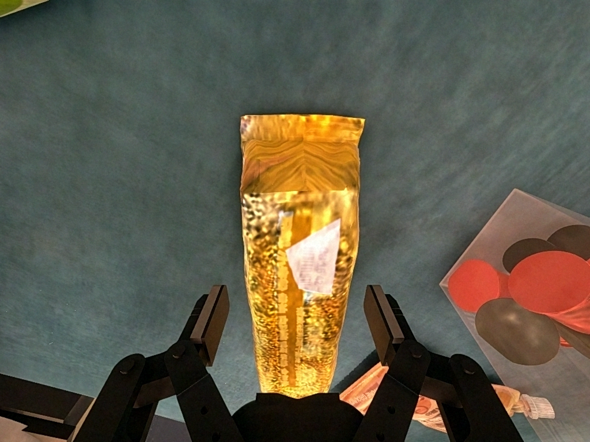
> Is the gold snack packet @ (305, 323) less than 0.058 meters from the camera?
No
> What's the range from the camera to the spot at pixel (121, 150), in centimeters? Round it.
Approx. 13 centimeters
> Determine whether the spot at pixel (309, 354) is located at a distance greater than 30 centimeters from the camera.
No
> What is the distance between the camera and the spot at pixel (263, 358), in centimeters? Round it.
Approx. 14 centimeters
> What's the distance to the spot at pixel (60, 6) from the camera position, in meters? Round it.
Approx. 0.10 meters
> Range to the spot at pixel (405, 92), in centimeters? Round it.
Approx. 12 centimeters
